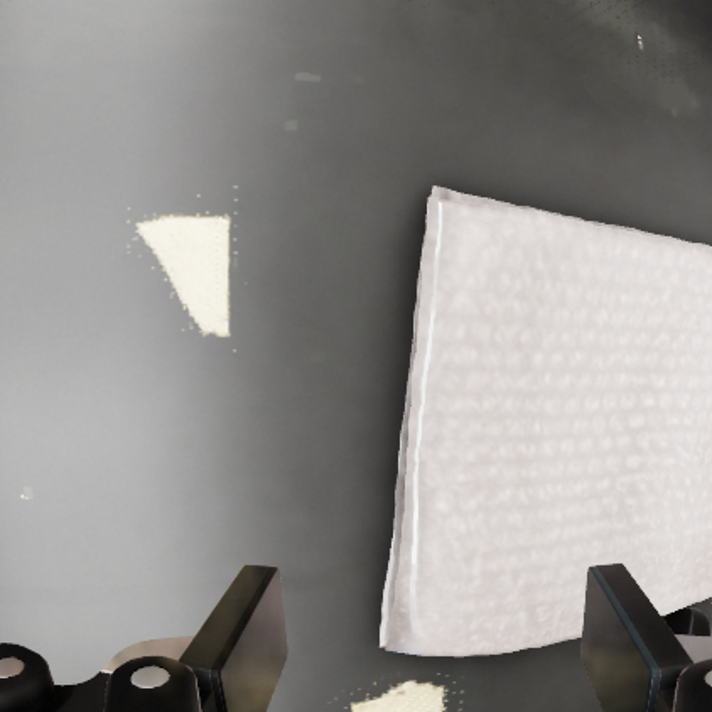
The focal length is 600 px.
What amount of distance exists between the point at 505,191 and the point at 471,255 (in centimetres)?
4.7

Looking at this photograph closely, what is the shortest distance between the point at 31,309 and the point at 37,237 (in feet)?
0.099

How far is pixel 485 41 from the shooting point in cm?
26.2

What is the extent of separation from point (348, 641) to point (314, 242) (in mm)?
187

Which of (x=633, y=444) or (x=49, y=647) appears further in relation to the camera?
(x=633, y=444)

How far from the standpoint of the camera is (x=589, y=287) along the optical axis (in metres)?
0.262

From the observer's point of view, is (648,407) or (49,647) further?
(648,407)

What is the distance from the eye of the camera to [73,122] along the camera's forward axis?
0.741 feet

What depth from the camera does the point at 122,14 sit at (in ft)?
0.739

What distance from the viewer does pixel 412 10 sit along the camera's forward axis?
253mm

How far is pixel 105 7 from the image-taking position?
0.223 meters

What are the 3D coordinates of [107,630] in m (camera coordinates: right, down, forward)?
(-0.117, 0.126, 0.244)

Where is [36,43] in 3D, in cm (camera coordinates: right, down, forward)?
(-14.7, -13.4, 21.8)

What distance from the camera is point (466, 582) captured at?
0.252 metres

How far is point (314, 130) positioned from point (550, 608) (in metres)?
0.249

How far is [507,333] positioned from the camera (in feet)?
0.823

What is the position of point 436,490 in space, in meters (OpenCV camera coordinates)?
(0.033, 0.057, 0.249)

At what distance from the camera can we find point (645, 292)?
274 mm

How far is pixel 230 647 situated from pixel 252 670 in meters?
0.011

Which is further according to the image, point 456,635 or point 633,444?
point 633,444

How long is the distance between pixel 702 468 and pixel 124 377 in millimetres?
296
